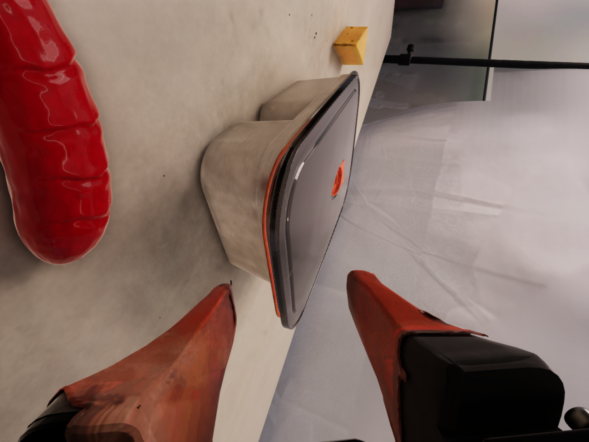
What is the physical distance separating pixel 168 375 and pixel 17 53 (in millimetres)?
91

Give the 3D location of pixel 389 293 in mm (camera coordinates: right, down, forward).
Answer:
(34, 26, 91)

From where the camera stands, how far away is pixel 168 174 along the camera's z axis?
0.502 feet

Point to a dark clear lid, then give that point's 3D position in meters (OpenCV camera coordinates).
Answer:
[297,176], at (0.001, -0.023, 0.133)

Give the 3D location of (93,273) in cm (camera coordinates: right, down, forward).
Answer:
(-9.9, 2.6, 12.6)

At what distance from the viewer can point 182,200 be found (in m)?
0.168

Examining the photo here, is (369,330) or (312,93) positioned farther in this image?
(312,93)

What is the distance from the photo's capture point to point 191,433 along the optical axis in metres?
0.068

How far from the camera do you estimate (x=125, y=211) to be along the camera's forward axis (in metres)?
0.133

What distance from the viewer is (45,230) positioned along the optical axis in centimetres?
8.5

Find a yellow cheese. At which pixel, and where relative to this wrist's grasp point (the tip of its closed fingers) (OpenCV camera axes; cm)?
[350, 52], offset (8.3, -27.9, 25.2)

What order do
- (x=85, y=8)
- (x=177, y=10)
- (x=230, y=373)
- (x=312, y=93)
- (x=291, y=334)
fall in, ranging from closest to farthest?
1. (x=85, y=8)
2. (x=177, y=10)
3. (x=312, y=93)
4. (x=230, y=373)
5. (x=291, y=334)

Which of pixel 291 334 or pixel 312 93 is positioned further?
pixel 291 334

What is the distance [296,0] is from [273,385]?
57.3cm

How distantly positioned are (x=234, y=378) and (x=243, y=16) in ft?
1.186

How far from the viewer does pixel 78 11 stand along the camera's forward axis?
0.098 meters

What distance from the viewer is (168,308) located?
0.179 m

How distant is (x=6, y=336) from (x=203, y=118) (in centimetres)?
14.2

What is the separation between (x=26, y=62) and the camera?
68 millimetres
